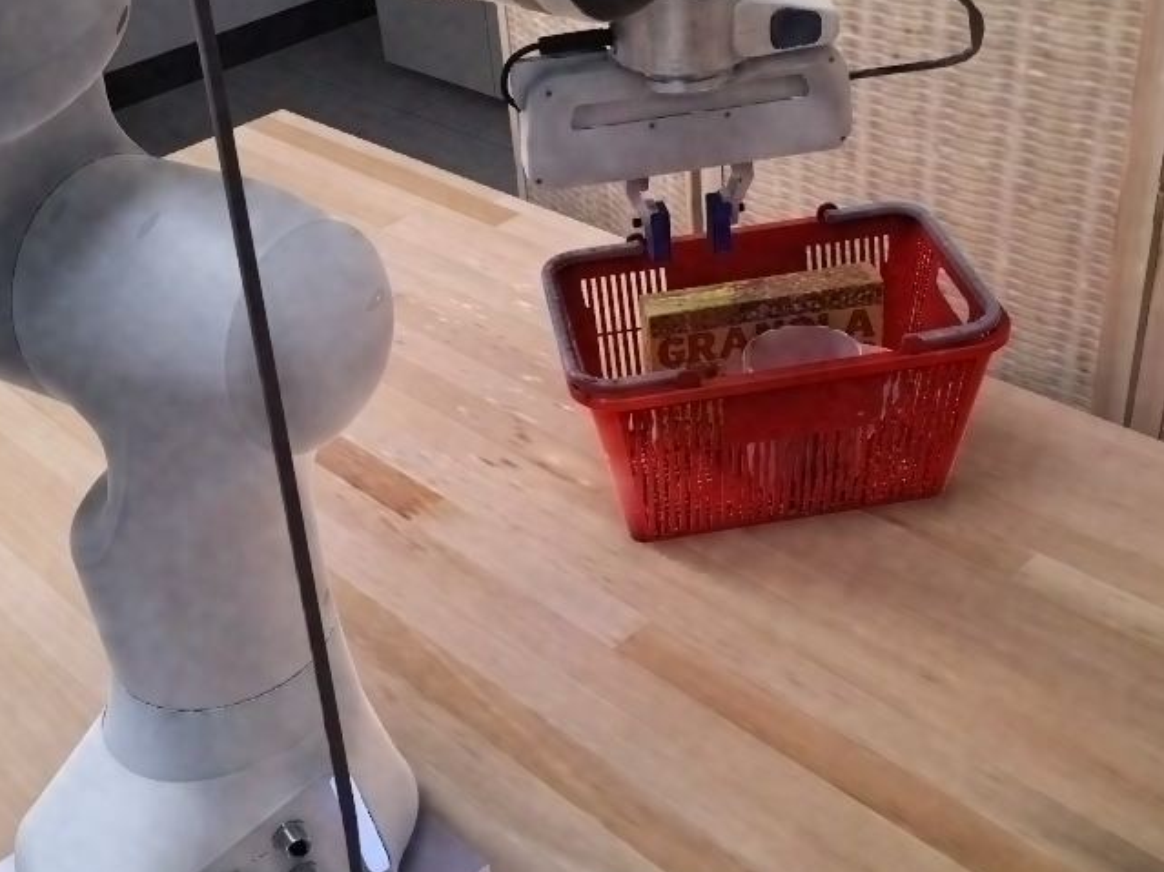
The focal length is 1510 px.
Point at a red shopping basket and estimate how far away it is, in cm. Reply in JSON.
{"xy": [760, 255], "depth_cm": 107.6}
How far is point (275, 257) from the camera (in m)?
0.55
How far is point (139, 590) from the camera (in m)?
0.65
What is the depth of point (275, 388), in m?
0.51
